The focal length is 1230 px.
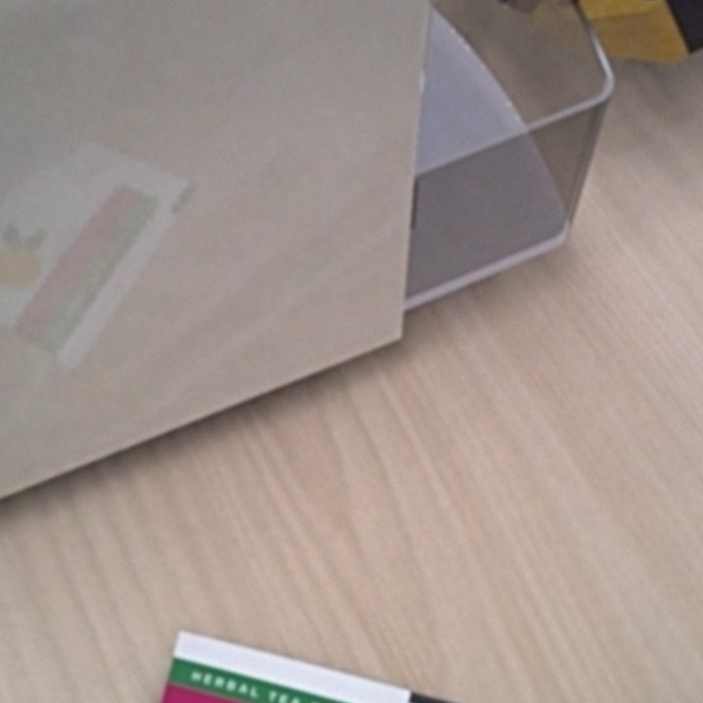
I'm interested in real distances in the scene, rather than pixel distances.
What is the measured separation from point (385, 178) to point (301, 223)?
20mm

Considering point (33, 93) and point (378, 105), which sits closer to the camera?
point (33, 93)

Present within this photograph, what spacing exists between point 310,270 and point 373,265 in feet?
0.057

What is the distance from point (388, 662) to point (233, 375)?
7.9 cm

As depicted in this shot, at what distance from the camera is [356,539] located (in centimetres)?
31.3

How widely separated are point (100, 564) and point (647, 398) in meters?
0.151

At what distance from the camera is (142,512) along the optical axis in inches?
12.45

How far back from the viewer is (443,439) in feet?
1.072

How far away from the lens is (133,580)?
0.307 meters

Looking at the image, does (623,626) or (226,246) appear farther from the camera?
(623,626)

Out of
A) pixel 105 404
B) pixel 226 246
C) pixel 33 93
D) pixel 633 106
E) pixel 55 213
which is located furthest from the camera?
pixel 633 106

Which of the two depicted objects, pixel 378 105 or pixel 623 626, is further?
pixel 623 626

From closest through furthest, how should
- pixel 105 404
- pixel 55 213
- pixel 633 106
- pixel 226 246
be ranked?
1. pixel 55 213
2. pixel 226 246
3. pixel 105 404
4. pixel 633 106

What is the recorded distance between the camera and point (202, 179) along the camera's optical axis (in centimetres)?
22.8

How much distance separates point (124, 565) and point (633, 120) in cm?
20.5

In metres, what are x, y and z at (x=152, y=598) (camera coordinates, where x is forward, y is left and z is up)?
(0.305, 0.050, -0.062)

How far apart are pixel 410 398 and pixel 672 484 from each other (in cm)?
7.2

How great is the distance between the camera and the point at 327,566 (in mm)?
309

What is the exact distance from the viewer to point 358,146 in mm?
241

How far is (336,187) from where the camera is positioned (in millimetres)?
249

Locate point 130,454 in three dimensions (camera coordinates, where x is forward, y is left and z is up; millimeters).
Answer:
(324, 59, -27)

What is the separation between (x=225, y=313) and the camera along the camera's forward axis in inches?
10.60

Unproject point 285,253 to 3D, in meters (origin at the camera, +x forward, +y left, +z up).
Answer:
(0.260, 0.014, 0.021)
